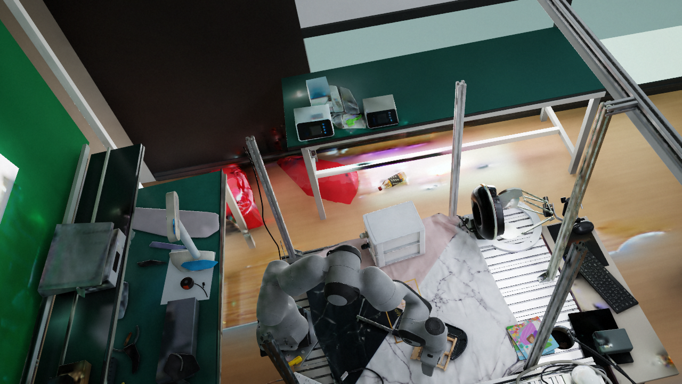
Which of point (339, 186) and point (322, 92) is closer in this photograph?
point (322, 92)

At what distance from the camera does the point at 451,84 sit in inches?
123.49

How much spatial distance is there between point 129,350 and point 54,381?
479 millimetres

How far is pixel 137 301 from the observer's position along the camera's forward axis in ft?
8.165

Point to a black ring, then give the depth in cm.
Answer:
(490, 220), 225.8 cm

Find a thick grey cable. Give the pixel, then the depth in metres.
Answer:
(609, 380), 1.924 metres

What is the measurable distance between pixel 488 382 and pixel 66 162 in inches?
83.88

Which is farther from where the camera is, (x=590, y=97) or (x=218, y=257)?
(x=590, y=97)

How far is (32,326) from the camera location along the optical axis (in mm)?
2078

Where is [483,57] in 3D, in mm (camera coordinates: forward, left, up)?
(3253, -877, 828)

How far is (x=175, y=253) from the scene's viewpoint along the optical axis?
8.585 ft

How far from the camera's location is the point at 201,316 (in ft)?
7.861

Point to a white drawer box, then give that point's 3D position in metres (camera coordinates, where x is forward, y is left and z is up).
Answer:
(396, 225), at (2.315, -0.244, -0.148)

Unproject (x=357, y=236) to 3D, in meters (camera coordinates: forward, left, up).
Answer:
(3.454, -0.106, -0.291)

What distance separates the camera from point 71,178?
100.75 inches

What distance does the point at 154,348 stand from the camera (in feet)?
7.637

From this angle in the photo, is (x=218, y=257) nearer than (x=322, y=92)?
Yes

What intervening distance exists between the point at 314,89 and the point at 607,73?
5.676 feet

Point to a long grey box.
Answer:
(184, 321)

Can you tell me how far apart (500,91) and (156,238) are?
205.9cm

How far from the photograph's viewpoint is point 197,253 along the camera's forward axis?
8.288ft
